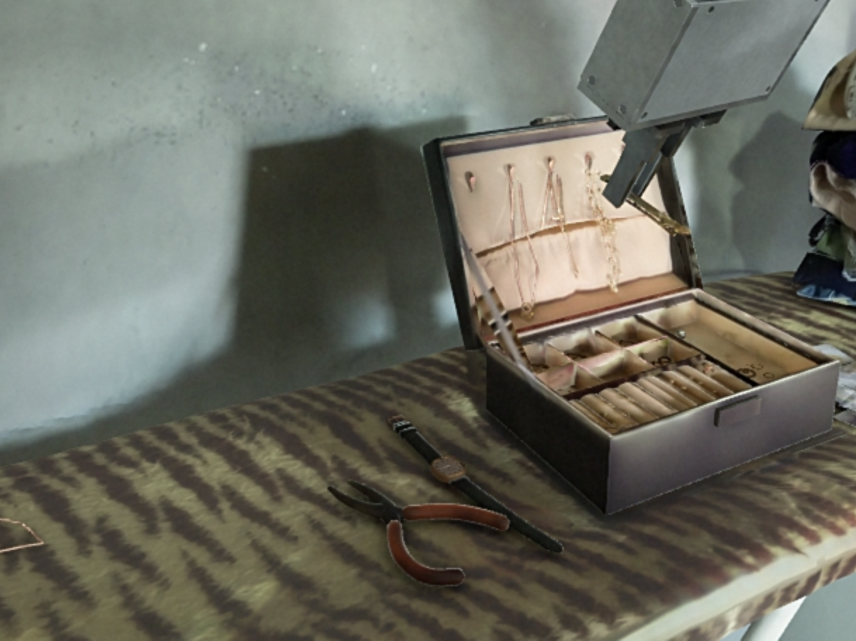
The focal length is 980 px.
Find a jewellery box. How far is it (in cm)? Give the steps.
Pixel: (534, 225)
Edge pixels: (433, 139), (737, 465)
Apparent size = √((737 - 433)² + (465 - 139)²) = 446 px
Actual size ≈ 31.0 cm
Depth = focal length · actual size / apparent size = 980 · 31.0 / 446 = 68.1 cm
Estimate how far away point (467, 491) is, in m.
0.613
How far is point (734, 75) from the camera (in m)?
0.587
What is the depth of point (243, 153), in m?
0.768
